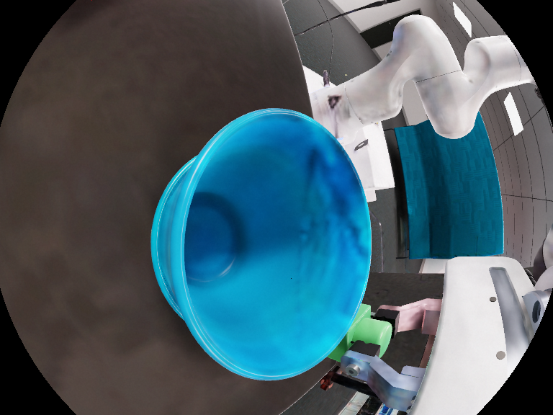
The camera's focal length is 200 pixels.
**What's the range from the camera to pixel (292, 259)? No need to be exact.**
10 cm

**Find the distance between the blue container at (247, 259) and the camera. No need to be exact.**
12 cm

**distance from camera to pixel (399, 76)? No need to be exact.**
25 cm

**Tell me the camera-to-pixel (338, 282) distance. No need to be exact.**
8 cm

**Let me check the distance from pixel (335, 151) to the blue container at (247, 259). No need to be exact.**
9 cm

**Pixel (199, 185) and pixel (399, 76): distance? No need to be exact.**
37 cm

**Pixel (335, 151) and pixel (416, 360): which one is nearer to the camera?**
pixel (335, 151)

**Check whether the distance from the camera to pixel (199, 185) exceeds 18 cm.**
no

